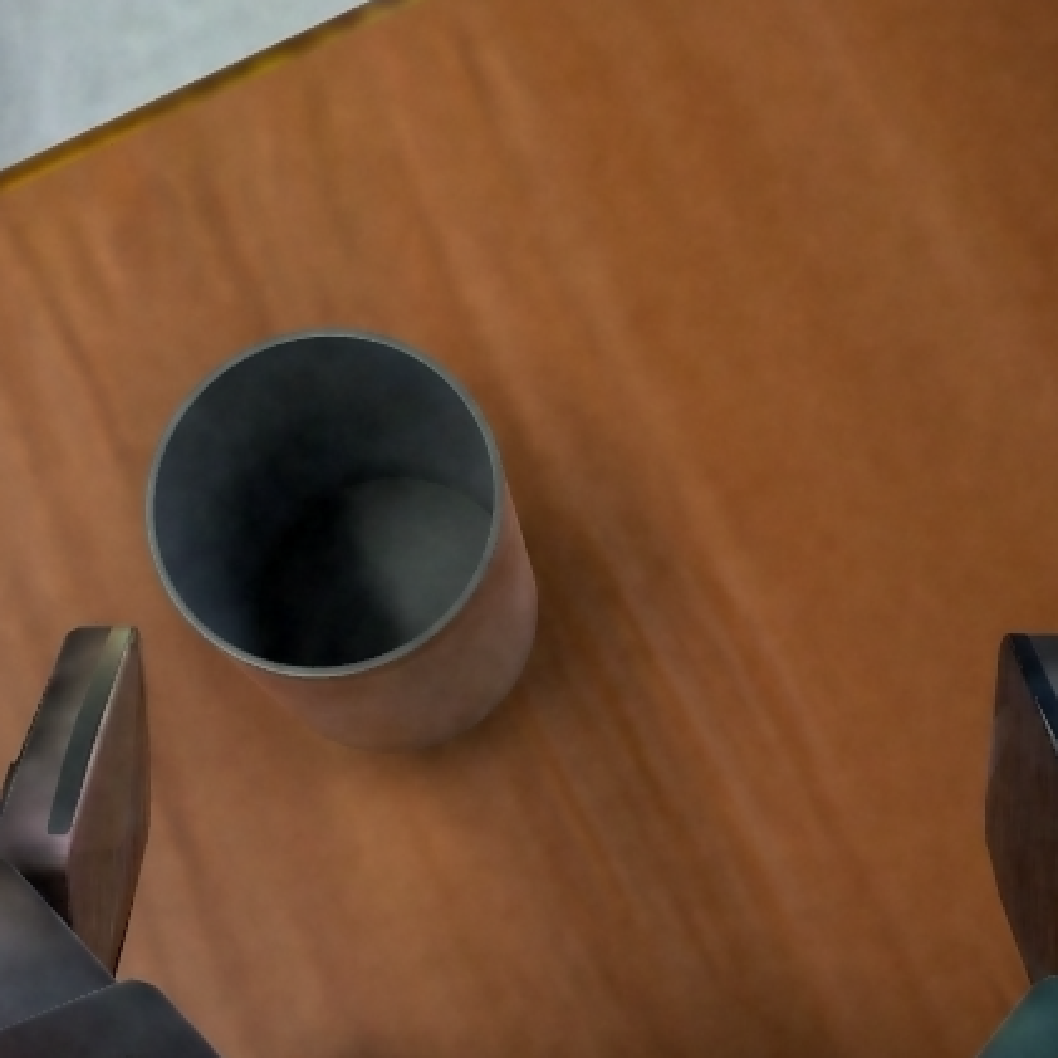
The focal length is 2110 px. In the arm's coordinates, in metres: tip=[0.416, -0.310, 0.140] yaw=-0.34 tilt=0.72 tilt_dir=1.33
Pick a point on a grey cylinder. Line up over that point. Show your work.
Grey cylinder: pixel (385, 468)
Spot straight below the gripper: (609, 815)
Error right in the image ≈ -0.033 m
Error up in the image ≈ 0.051 m
Image right, in the arm's axes = (cos(yaw), sin(yaw)) = (cos(-0.34), sin(-0.34)) = (0.943, -0.333)
Image up, in the arm's axes = (-sin(yaw), cos(yaw)) = (0.333, 0.943)
Move = error right × image right + error up × image up = -0.033 × (0.943, -0.333) + 0.051 × (0.333, 0.943) = (-0.014, 0.059) m
Goal = tip + move = (0.416, -0.310) + (-0.014, 0.059) = (0.402, -0.251) m
Length of the move = √((-0.014)² + 0.059²) = 0.061 m
Lined up before the move (within 0.02 m)? 0.061 ≥ 0.02, so no
